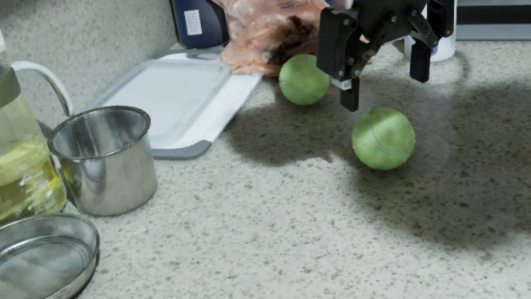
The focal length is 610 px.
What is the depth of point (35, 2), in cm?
73.0
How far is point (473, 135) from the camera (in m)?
0.699
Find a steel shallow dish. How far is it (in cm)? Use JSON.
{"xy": [17, 288], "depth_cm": 54.7}
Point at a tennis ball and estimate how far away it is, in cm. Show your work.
Location: (392, 129)
Edges: (361, 161), (405, 116)
Apparent span = sqrt((405 - 361)**2 + (161 - 116)**2) = 63 px
True span ~ 6.6 cm
Distance = focal length * true span / apparent span = 610 * 6.6 / 63 = 63.9 cm
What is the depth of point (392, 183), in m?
0.636
